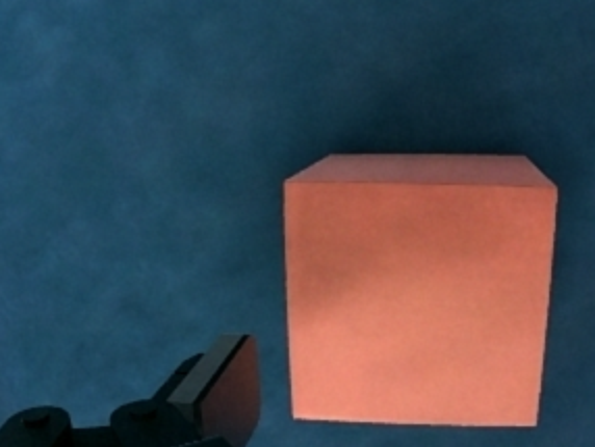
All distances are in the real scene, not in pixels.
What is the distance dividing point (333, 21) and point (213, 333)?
0.425ft

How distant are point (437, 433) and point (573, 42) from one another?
0.527 ft

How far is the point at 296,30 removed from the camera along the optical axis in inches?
9.38

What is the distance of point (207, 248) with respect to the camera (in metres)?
0.26

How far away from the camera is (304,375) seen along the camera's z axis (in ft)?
0.62

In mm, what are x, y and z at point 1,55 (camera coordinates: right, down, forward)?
(-128, -71, 265)

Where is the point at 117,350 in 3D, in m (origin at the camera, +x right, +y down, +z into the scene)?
(-0.078, 0.053, 0.281)

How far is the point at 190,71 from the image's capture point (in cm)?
25.0

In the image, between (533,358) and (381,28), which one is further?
(381,28)

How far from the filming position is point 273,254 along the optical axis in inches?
10.13

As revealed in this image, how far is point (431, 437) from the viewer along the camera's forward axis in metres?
0.26

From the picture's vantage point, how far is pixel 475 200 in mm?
169

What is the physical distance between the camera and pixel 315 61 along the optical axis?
23.9cm

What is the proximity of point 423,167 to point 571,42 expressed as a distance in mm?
76

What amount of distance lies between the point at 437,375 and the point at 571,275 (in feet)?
0.28
